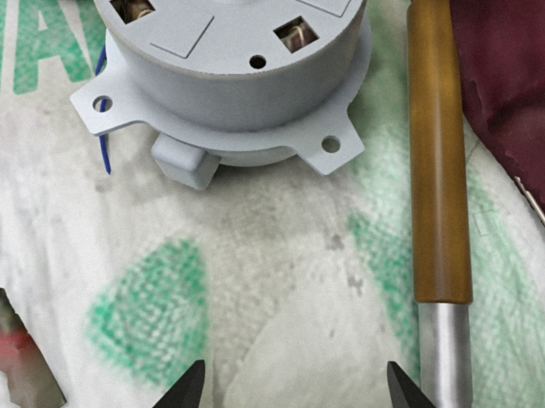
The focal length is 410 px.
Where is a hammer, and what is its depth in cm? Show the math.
Pixel: (438, 136)
Edge pixels: (411, 214), (468, 213)
Span in pixels = sqrt((468 - 411)^2 + (214 - 213)^2) = 57 px
Physical span: about 2.5 cm
Depth = focal length * physical span / span in pixels = 410 * 2.5 / 57 = 18.0 cm
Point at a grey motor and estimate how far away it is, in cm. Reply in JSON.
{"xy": [196, 14], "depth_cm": 13.8}
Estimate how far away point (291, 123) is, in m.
0.171
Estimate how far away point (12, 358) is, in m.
0.167
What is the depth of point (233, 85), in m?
0.136
